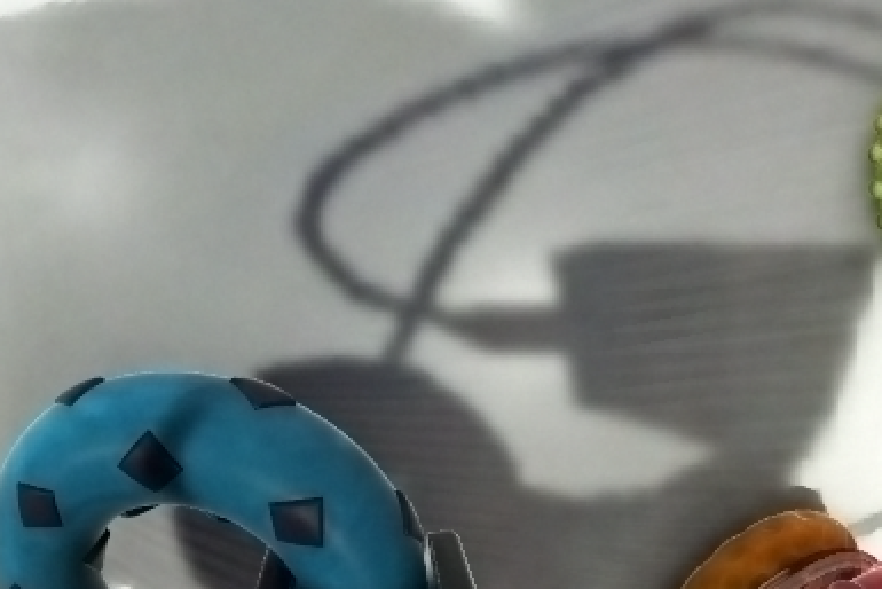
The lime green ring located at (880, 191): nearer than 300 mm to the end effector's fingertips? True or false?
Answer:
true
